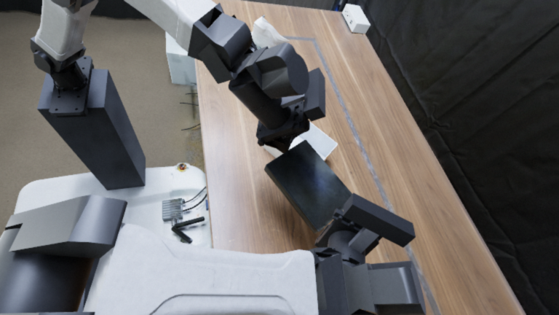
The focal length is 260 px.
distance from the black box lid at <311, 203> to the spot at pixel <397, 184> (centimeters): 38.5
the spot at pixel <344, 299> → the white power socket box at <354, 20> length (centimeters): 112.5
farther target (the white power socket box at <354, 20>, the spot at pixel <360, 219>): white power socket box at <354, 20>
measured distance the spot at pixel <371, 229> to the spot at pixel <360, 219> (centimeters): 2.1
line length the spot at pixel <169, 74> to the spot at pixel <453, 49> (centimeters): 177.6
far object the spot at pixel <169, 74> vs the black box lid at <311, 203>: spot at pixel <169, 74>
